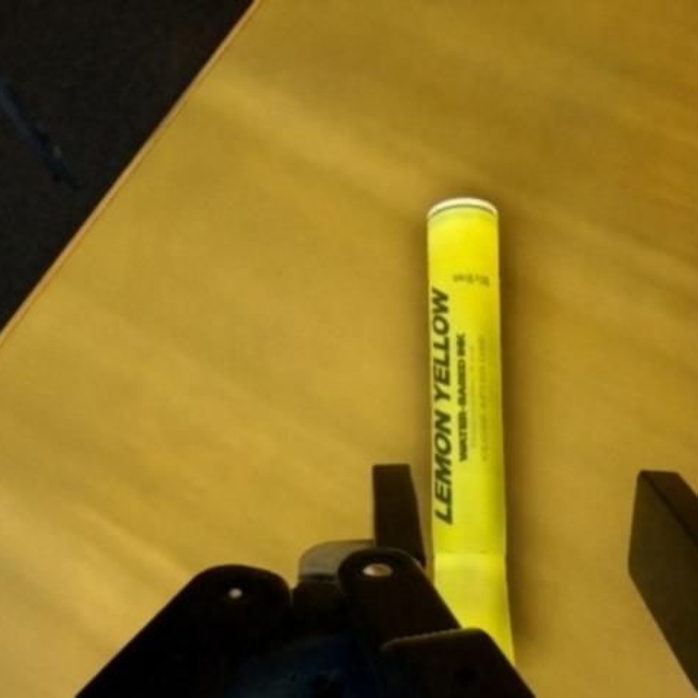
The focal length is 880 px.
### What distance is the yellow cylinder near x=470, y=432 from the robot's fingertips?
roughly 38 mm

### Which is closer to the end-of-arm tool, the surface at x=303, y=134 or the surface at x=262, y=54?
the surface at x=303, y=134

